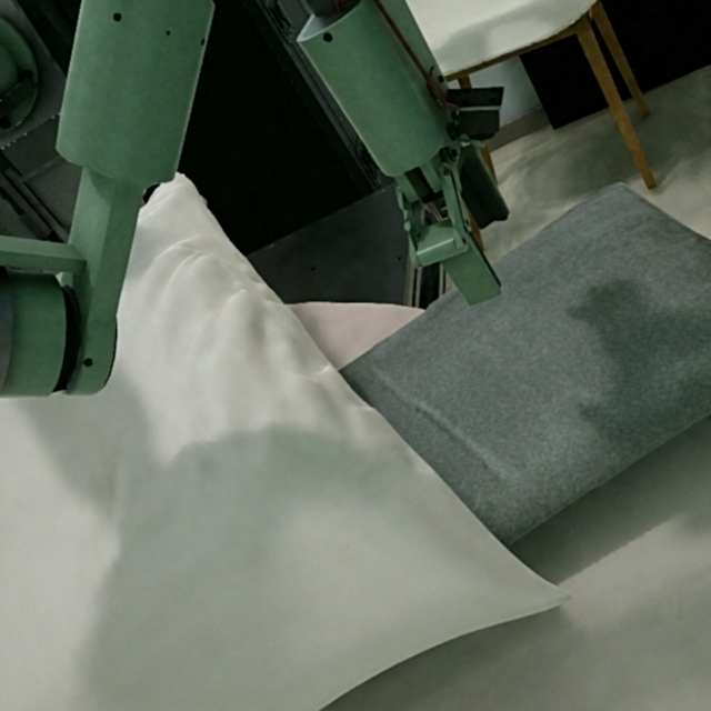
- Depth to point (568, 307), please.
1) 0.353 metres 2) 0.646 metres 3) 0.192 metres 4) 1.185 metres
- 2) 0.646 metres
- Could you work out the distance between point (374, 372) and point (598, 317)?
1) 0.202 metres 2) 0.124 metres
- 1) 0.202 metres
- I'm trying to tell which is farther from the camera, point (154, 36) or point (598, 317).
1) point (598, 317) 2) point (154, 36)
- 1) point (598, 317)
- depth from camera for point (61, 332)
1) 0.449 metres 2) 0.187 metres 3) 0.121 metres 4) 0.290 metres
- 1) 0.449 metres
- Please report the distance between the lens and point (563, 6).
1) 2.956 metres 2) 1.554 metres 3) 0.817 metres 4) 0.429 metres
- 2) 1.554 metres
- What's the distance from my viewpoint to point (596, 267)?
1) 1.211 metres 2) 0.670 metres 3) 2.189 metres
- 2) 0.670 metres
- Say the depth of point (374, 372).
1) 0.741 metres 2) 1.122 metres 3) 1.699 metres
- 1) 0.741 metres
- what is distance between point (568, 307) and point (596, 267)
1) 0.077 metres 2) 0.048 metres 3) 0.030 metres
- 2) 0.048 metres
